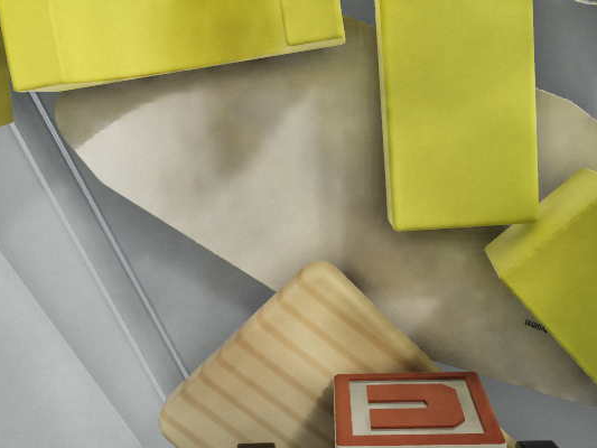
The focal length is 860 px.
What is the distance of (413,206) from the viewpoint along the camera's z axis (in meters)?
0.164

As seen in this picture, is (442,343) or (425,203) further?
(442,343)

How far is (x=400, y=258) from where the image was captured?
0.182 metres

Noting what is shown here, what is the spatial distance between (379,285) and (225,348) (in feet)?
0.115

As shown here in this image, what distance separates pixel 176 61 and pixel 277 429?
0.260ft

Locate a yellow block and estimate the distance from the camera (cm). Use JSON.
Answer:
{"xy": [439, 73], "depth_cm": 16.0}

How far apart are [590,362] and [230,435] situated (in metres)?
0.075

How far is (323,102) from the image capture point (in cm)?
17.5

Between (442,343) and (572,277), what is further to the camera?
(442,343)

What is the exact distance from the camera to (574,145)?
0.176m

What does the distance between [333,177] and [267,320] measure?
33 millimetres

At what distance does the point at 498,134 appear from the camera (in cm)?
16.1

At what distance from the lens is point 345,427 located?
156 millimetres

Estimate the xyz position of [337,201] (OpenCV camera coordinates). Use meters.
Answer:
(0.008, -0.005, 0.180)

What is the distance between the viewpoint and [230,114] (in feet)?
0.580

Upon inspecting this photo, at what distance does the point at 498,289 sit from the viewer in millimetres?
183

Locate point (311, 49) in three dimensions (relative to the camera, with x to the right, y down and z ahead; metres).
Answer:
(0.003, -0.035, 0.173)
